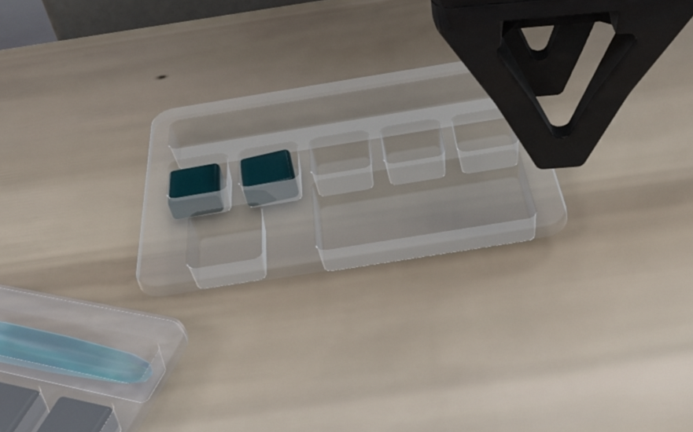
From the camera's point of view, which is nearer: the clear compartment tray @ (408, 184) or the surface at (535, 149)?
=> the surface at (535, 149)
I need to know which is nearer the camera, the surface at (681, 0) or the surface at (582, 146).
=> the surface at (681, 0)
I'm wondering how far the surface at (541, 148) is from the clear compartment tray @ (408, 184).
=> 9.0 cm
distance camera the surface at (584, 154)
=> 33.3 cm
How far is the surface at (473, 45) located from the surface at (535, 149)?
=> 5.4 cm
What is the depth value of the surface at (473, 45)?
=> 28.9 cm
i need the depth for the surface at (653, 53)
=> 29.3 cm
